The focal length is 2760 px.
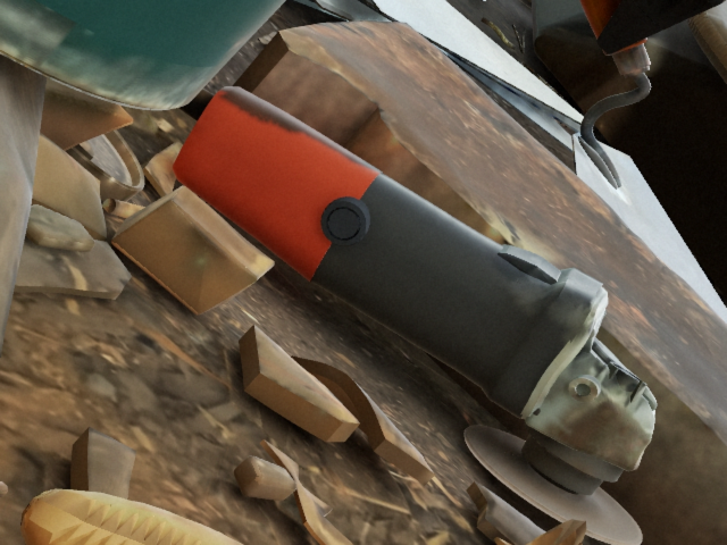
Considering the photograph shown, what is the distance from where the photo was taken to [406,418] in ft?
3.951

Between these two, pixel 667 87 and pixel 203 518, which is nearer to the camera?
pixel 203 518

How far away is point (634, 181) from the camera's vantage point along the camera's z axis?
5.237 ft

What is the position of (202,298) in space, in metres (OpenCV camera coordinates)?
(-0.064, 0.010, 1.096)

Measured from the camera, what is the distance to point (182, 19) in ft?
2.847

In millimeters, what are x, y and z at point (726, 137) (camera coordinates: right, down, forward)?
(231, -86, 1761)

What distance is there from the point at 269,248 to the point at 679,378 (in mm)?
212

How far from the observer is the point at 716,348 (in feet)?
4.548

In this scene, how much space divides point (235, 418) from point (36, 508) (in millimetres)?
275

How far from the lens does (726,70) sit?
1667 mm

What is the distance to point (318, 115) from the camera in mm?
1337

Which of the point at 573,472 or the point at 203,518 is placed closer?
the point at 203,518

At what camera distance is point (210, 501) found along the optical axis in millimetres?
966

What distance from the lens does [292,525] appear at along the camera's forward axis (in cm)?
100.6

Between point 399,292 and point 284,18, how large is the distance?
390 millimetres

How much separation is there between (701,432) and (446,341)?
13.9cm

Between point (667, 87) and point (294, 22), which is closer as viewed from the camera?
point (294, 22)
